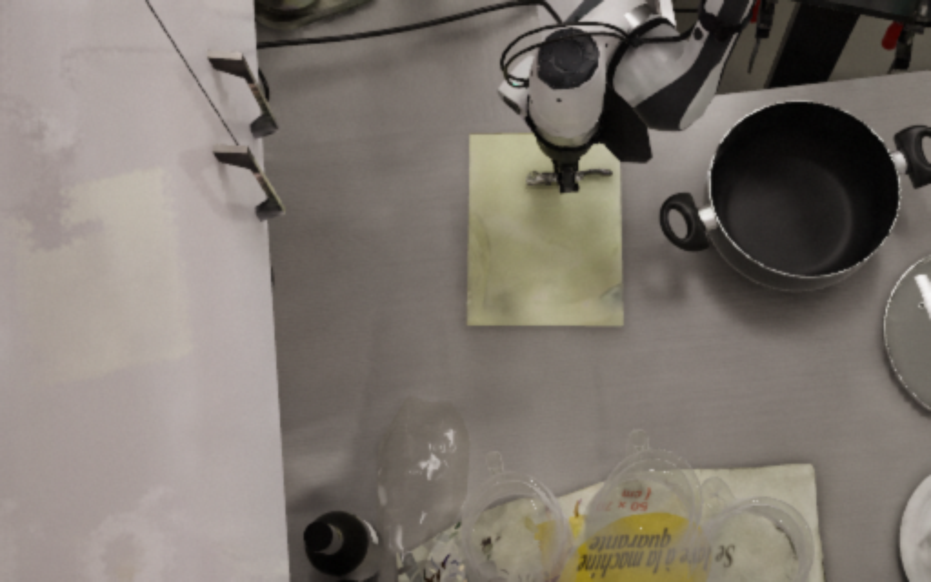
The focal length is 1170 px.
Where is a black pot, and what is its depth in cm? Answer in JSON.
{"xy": [784, 208], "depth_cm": 160.6}
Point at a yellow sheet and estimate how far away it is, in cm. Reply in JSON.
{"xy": [570, 264], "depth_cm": 160.3}
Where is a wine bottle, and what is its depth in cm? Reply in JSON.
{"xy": [355, 541], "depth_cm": 132.9}
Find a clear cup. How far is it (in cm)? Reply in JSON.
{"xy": [620, 542], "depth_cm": 134.5}
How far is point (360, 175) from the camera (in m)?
1.659
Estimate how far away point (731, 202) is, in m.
1.614
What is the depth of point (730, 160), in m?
1.619
